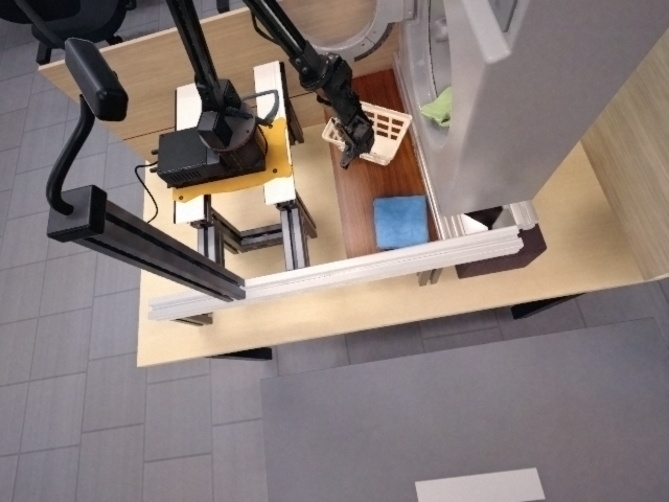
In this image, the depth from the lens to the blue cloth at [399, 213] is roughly 0.675 m.
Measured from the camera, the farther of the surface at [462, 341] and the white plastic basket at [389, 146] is the surface at [462, 341].
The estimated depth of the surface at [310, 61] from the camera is 0.425 m.
